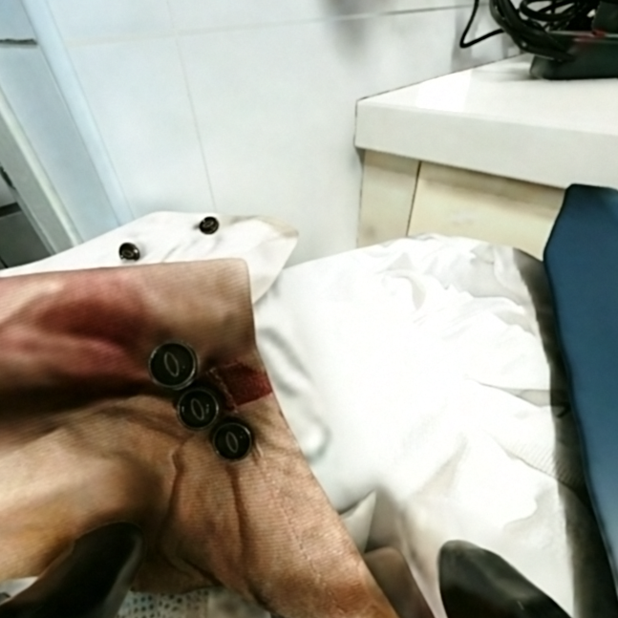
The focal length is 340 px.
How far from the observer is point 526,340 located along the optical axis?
0.495ft

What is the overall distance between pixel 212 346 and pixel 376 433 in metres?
0.081

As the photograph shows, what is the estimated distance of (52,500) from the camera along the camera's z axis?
7.7cm

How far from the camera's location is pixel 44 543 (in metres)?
0.080

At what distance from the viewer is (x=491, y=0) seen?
0.436m

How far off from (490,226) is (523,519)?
28.3 centimetres

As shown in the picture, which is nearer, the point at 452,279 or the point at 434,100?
the point at 452,279

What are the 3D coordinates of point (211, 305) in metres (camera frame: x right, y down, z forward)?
(-0.023, 0.002, 0.082)

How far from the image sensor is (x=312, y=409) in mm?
141

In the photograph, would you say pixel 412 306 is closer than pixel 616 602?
No

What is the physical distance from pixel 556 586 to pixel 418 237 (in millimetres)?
177

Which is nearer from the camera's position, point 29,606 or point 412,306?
point 29,606

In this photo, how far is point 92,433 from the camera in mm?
81

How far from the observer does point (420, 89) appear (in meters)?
0.395

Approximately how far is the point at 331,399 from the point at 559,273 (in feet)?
0.399

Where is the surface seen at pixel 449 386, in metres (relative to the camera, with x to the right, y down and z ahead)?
(0.058, 0.036, 0.137)

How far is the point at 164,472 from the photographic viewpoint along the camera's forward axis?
0.085 meters

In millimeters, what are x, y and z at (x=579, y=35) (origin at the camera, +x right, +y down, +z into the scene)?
(247, -235, 373)

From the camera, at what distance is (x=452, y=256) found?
194mm

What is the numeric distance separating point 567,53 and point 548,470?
1.370ft

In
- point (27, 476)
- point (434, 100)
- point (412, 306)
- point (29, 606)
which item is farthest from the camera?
point (434, 100)

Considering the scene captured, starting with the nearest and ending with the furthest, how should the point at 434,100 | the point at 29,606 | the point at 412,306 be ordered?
the point at 29,606
the point at 412,306
the point at 434,100
